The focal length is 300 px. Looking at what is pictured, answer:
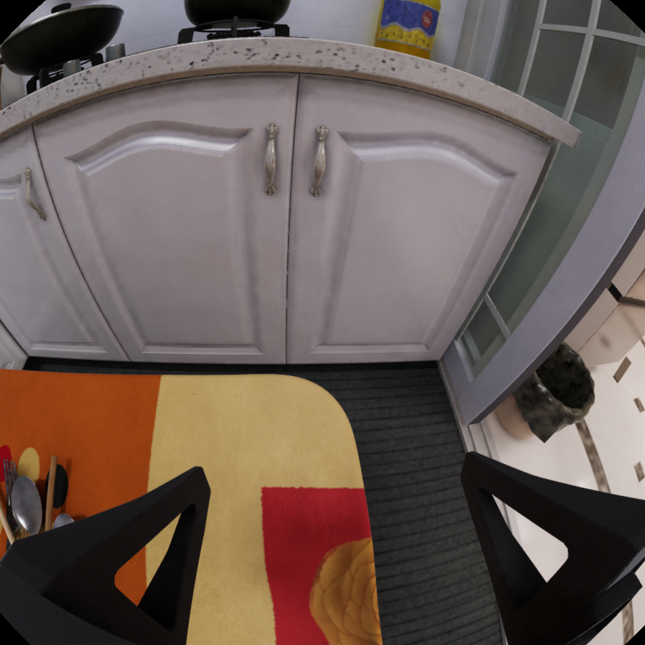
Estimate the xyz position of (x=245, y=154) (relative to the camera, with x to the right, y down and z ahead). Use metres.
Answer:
(-0.114, -0.249, 0.384)

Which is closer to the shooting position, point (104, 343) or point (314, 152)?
point (314, 152)

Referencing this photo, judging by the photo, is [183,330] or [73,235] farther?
[183,330]

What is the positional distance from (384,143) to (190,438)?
0.454m

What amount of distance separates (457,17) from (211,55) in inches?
35.46

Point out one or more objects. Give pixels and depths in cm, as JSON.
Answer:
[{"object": "white cabinet", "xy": [14, 221], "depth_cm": 35.3}, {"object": "brown chopstick", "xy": [53, 464], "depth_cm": 14.6}]

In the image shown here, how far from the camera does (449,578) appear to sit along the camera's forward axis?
49.5 centimetres

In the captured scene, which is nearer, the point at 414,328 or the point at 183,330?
the point at 183,330

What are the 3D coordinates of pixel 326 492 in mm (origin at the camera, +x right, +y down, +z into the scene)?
(3, 121, 188)

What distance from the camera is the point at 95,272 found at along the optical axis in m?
0.491

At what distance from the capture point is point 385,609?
17.60 inches

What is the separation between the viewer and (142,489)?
16.9 centimetres

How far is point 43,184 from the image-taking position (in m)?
0.328

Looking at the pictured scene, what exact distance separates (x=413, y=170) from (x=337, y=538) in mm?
482

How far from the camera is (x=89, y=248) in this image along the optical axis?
17.65 inches

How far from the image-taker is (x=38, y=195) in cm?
33.9

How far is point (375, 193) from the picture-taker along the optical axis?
44.7cm

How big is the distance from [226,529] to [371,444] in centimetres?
64.4
